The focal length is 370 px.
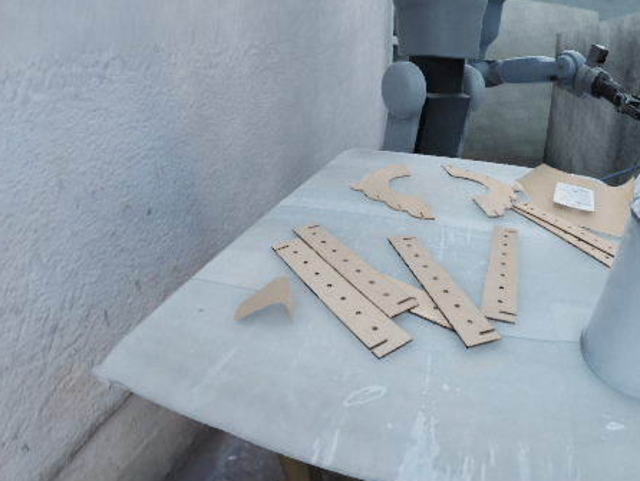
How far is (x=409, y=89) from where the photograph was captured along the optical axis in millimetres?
802

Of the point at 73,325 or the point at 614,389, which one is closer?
the point at 614,389

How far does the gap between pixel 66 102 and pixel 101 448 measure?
24.68 inches

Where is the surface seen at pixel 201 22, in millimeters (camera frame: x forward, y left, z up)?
(654, 253, 442)

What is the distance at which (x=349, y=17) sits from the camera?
135.9cm

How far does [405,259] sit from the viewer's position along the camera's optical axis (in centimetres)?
39.7

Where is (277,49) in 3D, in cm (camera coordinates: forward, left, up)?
(94.4, 12.5, 52.7)

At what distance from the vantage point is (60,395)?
497 millimetres

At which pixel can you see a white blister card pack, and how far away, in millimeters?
(577, 198), 519 millimeters

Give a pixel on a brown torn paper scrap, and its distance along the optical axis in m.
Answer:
[277, 289], 0.321 m

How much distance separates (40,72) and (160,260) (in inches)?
16.68

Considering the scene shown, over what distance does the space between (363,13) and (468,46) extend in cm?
94.8

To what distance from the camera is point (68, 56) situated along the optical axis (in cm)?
41.7

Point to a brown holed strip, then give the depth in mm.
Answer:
[449, 295], 335 mm

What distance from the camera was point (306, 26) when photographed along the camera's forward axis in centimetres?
105.7

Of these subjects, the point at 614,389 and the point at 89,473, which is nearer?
the point at 614,389

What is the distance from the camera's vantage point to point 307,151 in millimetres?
1262

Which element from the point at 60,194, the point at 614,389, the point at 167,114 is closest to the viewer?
the point at 614,389

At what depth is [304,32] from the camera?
1.058 metres

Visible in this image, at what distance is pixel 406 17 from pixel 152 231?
758 mm
